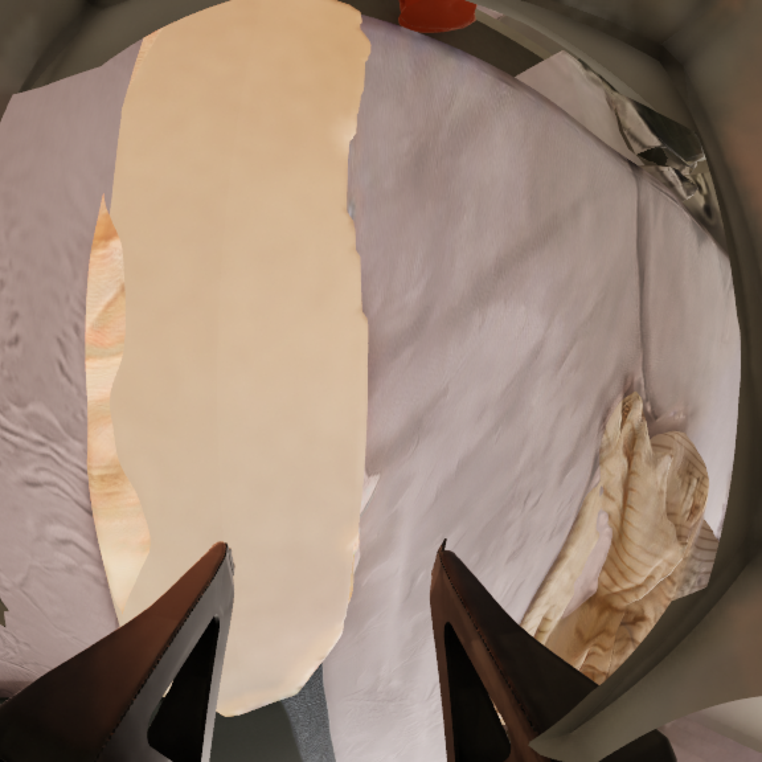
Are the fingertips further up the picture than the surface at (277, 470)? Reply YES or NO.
NO
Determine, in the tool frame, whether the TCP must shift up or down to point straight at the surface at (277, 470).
down
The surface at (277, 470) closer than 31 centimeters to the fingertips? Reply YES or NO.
YES
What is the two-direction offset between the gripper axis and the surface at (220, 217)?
6.8 centimeters left; 8.4 centimeters up
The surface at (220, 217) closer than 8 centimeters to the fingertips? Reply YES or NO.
NO
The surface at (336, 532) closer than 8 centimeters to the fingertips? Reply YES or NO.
NO
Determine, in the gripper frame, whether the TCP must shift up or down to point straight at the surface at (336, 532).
down
